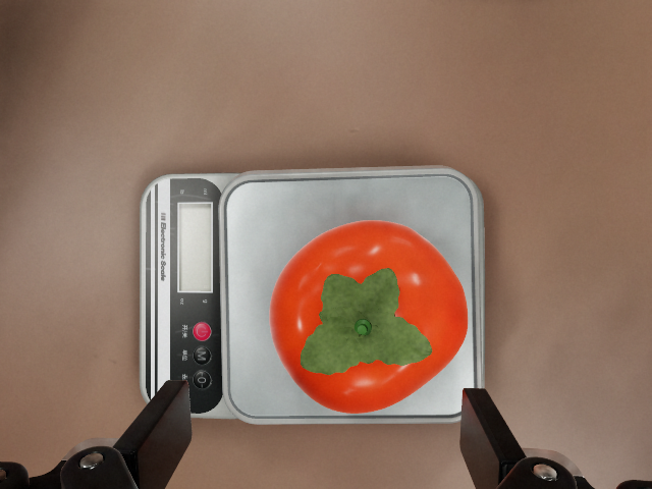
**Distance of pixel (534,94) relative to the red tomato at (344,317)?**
20.3 cm

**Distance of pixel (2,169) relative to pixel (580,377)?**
39.6 cm

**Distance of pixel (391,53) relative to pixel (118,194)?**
19.8 cm

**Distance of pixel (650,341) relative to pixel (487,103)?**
18.2 cm

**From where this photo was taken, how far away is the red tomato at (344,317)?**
19.0 cm

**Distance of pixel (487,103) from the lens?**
29.0 cm

